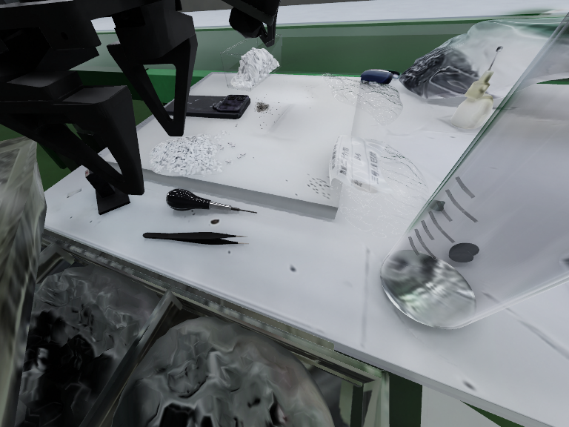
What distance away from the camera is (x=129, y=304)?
13.4cm

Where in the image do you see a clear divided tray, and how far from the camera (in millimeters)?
(338, 372), 130 millimeters

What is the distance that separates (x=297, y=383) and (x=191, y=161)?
28.2 centimetres

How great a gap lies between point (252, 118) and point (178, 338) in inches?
14.57

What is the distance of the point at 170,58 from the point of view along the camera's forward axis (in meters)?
0.15

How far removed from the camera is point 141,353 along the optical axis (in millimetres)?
110

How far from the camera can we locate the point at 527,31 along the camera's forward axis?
39.9 cm

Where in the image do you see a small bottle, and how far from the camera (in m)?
[464, 112], 0.406 m

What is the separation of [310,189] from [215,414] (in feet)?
0.73

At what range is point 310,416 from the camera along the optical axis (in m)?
0.10

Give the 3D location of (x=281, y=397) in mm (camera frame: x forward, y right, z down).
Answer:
(107, -4, 89)

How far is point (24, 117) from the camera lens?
0.08 m

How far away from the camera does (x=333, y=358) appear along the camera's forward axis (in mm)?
114

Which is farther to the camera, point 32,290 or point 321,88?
point 321,88

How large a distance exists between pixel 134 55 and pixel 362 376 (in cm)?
20.7

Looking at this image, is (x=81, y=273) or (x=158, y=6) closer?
(x=158, y=6)

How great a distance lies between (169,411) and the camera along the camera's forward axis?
0.312 feet

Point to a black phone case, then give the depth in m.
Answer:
(226, 110), 0.388 m

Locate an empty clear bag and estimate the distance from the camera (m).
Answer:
(378, 104), 0.431 m

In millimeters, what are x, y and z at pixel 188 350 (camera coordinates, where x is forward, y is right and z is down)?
(114, -55, 76)

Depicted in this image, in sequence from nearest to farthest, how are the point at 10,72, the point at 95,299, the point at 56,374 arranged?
the point at 10,72 → the point at 56,374 → the point at 95,299
